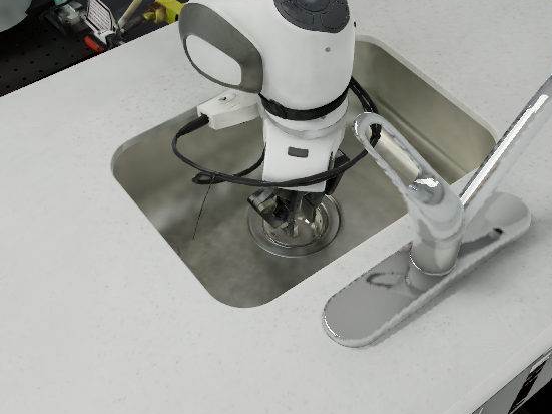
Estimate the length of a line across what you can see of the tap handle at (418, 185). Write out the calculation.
True span ≈ 12.7 cm
Endpoints: (373, 113), (450, 235)
Span in the image = √((450 − 373)² + (235 − 113)²) = 144 px
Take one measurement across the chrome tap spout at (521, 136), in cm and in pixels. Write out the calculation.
True span ≈ 2.5 cm
Endpoints: (509, 126), (530, 144)
Span in the image = √((530 − 509)² + (144 − 126)²) = 28 px
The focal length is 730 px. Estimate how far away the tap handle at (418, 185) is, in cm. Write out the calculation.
Distance from the camera = focal length × true span / span in the image = 730 × 12.7 / 144 = 64.4 cm
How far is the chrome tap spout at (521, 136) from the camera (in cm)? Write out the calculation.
Distance from the camera = focal length × true span / span in the image = 730 × 2.5 / 28 = 65.2 cm
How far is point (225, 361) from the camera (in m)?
0.65
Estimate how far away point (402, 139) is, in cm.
64.3
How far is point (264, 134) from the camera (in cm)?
76.3
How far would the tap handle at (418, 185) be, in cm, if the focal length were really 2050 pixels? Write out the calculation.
Distance from the camera = focal length × true span / span in the image = 2050 × 12.7 / 144 = 180.8 cm
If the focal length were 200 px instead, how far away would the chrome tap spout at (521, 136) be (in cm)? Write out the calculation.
Distance from the camera = focal length × true span / span in the image = 200 × 2.5 / 28 = 17.9 cm
